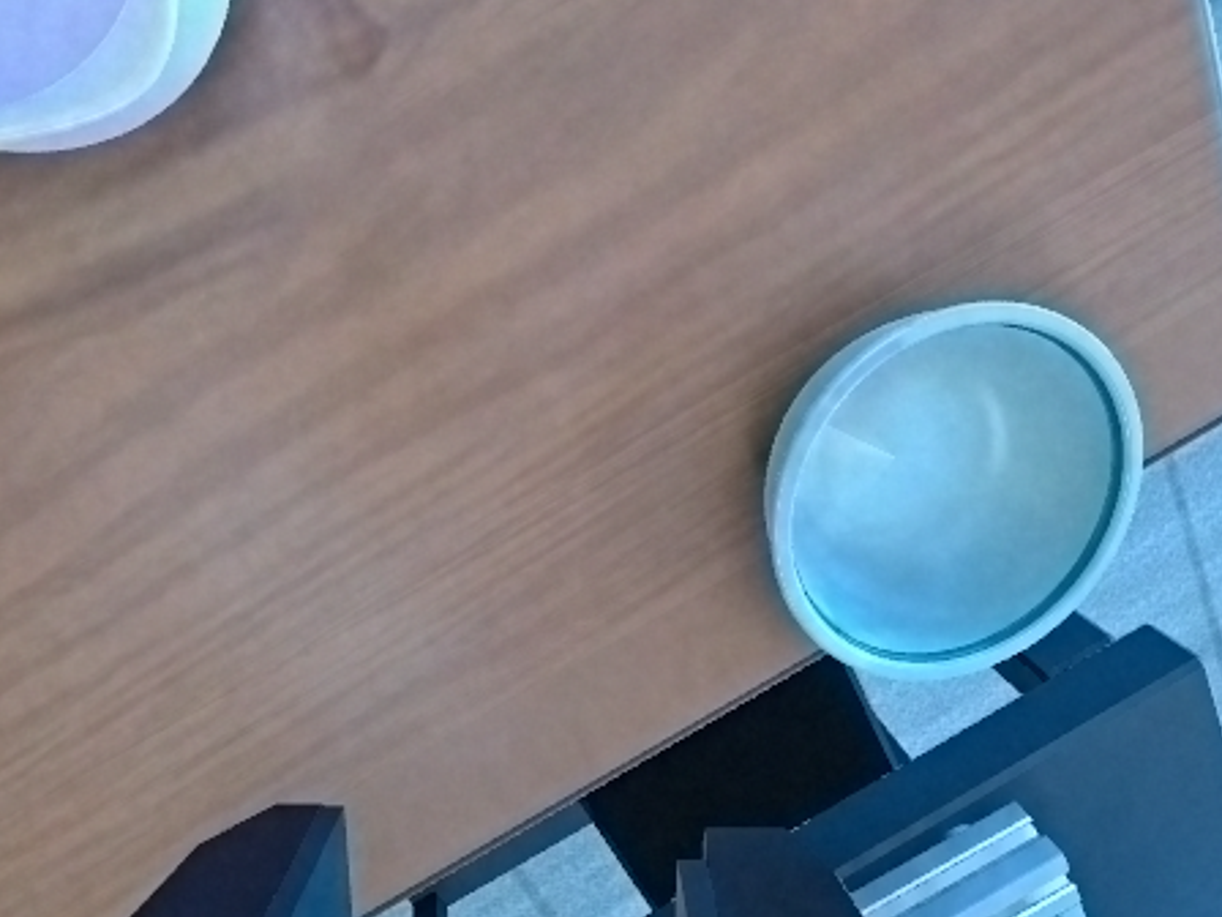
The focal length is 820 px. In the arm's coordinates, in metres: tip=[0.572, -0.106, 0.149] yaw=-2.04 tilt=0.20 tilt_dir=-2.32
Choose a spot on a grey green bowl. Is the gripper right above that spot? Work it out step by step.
Grey green bowl: at (980, 533)
Going straight down, the gripper lands at: (466, 538)
Offset right in the image: about 0.105 m
Offset up in the image: about -0.005 m
Image right, in the arm's axes = (cos(yaw), sin(yaw)) = (cos(-2.04), sin(-2.04)) = (-0.452, -0.892)
Image up, in the arm's axes = (-sin(yaw), cos(yaw)) = (0.892, -0.452)
Move = offset right * image right + offset up * image up = 0.105 * (-0.452, -0.892) + (-0.005) * (0.892, -0.452) = (-0.052, -0.091) m
Goal = tip + move = (0.572, -0.106) + (-0.052, -0.091) = (0.520, -0.197) m
Distance to move = sqrt((-0.052)^2 + (-0.091)^2) = 0.105 m
Lined up (within 0.02 m)? 0.105 >= 0.02, so no
